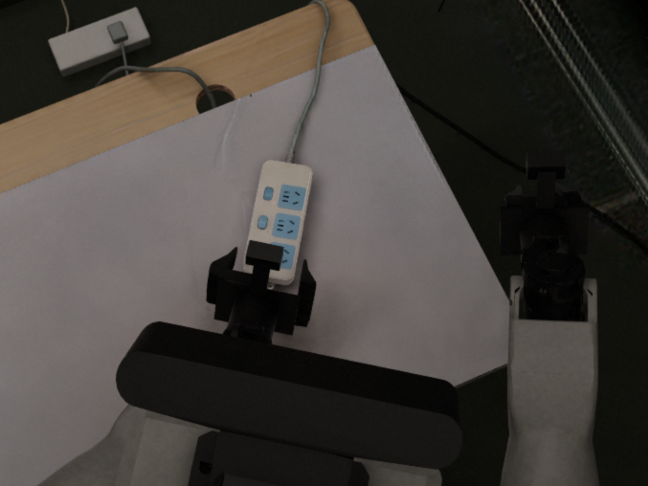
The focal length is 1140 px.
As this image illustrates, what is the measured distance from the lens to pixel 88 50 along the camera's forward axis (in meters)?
2.352

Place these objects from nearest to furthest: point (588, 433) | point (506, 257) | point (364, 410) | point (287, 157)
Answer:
point (364, 410), point (588, 433), point (287, 157), point (506, 257)

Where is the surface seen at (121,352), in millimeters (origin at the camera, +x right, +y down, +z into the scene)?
(-270, 146, 1517)

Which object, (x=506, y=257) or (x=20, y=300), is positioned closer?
(x=20, y=300)

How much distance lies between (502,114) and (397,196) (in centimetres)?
84.6

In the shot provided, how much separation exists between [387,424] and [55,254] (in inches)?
42.11

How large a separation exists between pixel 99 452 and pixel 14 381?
0.332m

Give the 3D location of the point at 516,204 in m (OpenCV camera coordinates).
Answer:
(0.228, -0.046, 1.357)

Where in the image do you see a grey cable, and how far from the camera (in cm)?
(158,69), 163.3 cm

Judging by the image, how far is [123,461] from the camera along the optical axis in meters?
0.664

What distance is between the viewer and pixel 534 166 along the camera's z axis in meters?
1.295

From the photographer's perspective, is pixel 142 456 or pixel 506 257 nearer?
pixel 142 456

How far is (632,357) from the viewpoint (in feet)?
7.299

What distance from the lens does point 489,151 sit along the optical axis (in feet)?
7.670

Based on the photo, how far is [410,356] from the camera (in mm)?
1528

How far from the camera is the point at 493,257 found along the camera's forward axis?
7.472 feet

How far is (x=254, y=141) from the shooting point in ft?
5.302

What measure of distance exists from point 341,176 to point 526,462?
570mm
